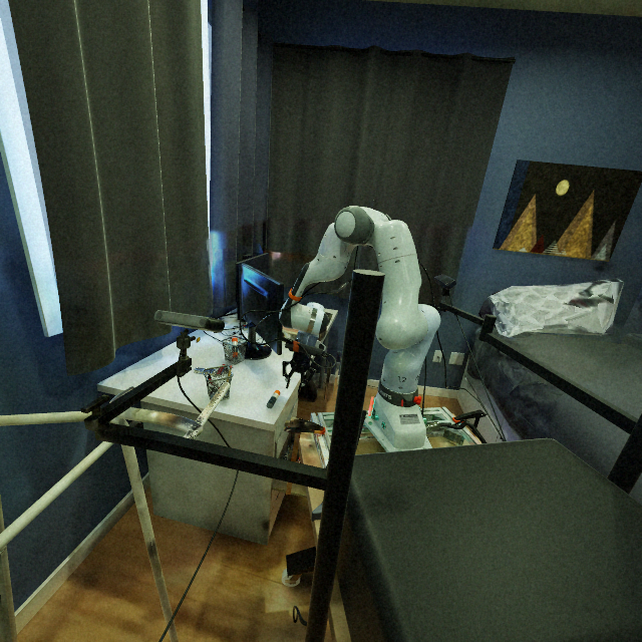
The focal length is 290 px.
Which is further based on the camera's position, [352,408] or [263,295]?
[263,295]

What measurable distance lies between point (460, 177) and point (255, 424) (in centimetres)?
213.5

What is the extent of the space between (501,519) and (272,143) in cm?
238.1

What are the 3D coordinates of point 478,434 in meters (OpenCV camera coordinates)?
(0.463, 0.334, 0.851)

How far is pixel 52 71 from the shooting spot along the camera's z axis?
0.724 metres

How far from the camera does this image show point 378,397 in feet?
2.963

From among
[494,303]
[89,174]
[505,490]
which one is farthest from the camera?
[494,303]

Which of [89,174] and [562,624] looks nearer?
[562,624]

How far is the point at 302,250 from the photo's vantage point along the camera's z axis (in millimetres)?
2339

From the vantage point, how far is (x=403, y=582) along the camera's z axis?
380 mm

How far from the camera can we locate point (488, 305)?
86.15 inches

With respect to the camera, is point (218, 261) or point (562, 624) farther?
point (218, 261)

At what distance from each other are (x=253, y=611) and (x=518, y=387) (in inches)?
65.72

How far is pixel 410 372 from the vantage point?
2.730ft

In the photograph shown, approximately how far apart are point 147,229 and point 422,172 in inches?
72.69

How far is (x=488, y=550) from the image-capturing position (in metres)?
0.430

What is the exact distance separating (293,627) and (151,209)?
167.2 cm

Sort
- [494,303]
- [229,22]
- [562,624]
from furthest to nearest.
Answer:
1. [494,303]
2. [229,22]
3. [562,624]

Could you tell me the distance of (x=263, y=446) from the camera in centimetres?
114.7

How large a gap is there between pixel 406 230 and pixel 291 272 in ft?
5.570

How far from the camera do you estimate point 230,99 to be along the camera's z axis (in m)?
1.549

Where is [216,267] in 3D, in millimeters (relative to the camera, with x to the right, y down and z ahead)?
(-625, -320, 1732)

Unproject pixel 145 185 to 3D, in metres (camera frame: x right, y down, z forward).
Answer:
(-0.663, -0.515, 1.101)
